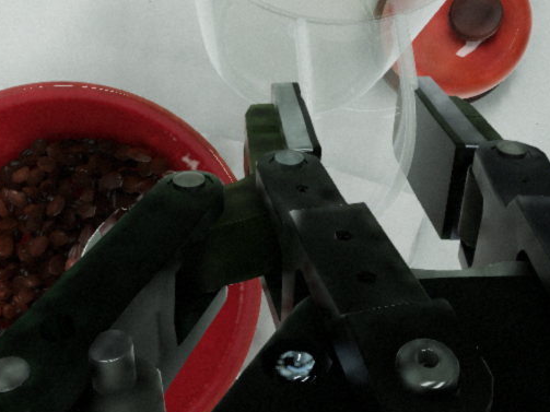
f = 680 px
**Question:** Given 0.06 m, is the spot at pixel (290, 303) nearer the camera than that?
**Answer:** No

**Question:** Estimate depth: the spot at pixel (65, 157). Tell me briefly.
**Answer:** 0.308 m from the camera.

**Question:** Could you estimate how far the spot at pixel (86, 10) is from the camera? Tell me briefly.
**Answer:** Close to 0.320 m.

